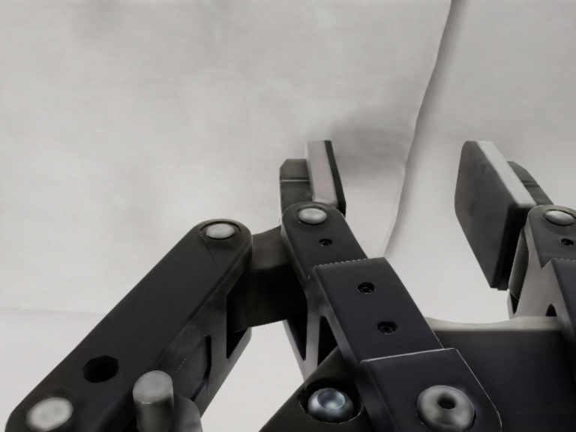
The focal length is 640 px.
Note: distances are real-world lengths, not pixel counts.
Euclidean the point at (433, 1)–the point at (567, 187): 87 mm
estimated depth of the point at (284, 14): 149 mm
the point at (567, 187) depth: 201 mm
